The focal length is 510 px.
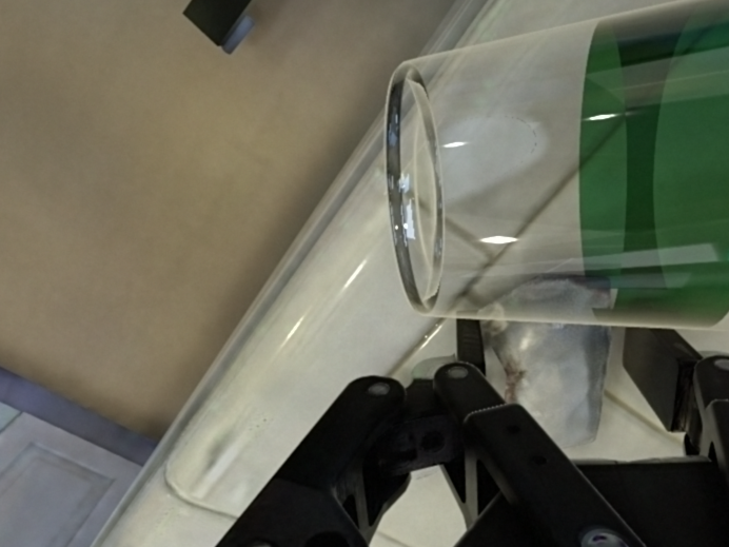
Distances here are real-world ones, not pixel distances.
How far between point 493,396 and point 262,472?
0.419ft

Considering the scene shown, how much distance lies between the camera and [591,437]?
0.541 feet

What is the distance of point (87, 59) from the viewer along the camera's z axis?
3.517 ft

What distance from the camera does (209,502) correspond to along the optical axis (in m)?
0.209

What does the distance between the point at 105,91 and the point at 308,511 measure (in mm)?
1180

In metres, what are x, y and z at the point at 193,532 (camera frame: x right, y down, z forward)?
(-0.069, 0.110, 0.220)

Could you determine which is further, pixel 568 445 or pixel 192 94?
pixel 192 94

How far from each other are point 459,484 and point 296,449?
1.59 inches

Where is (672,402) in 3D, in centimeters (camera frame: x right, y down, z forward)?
(8.0, 3.3, 11.8)

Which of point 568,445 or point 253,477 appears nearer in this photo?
point 568,445

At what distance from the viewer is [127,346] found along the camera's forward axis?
4.456ft

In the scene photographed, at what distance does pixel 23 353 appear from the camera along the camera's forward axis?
141.1cm

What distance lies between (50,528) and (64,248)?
2.002 feet

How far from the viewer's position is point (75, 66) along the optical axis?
3.549 feet

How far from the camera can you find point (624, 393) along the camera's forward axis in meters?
0.165

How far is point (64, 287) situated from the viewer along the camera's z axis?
130.6cm

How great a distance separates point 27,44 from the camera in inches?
42.44

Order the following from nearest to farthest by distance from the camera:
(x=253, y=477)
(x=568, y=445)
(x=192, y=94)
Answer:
(x=568, y=445) < (x=253, y=477) < (x=192, y=94)

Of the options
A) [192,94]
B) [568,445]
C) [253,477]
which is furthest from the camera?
[192,94]

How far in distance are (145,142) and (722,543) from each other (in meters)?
1.199

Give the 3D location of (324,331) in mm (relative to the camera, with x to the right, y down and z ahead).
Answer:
(-11, 20, 167)

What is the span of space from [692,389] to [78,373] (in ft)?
5.078
